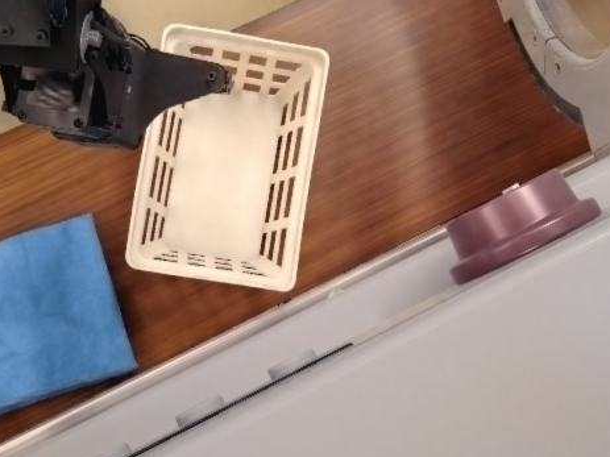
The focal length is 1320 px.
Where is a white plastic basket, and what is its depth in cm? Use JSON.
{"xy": [211, 215], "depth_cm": 82.2}
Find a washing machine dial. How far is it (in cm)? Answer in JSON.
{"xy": [540, 224], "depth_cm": 37.8}
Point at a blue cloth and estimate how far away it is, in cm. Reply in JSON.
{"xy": [50, 344], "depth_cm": 79.4}
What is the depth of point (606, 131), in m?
0.64
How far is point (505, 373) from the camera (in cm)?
33.9
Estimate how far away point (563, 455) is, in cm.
33.7
